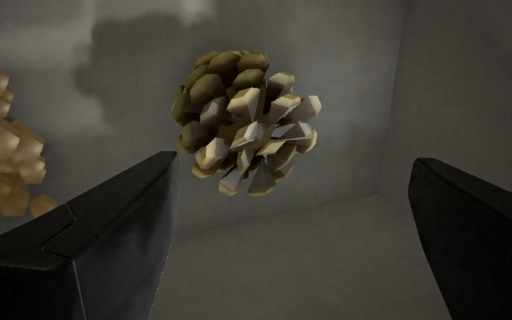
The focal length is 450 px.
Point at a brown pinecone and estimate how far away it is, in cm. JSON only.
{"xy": [218, 101], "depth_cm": 13.4}
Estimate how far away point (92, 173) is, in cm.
16.7
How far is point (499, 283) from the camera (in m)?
0.074
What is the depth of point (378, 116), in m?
0.210
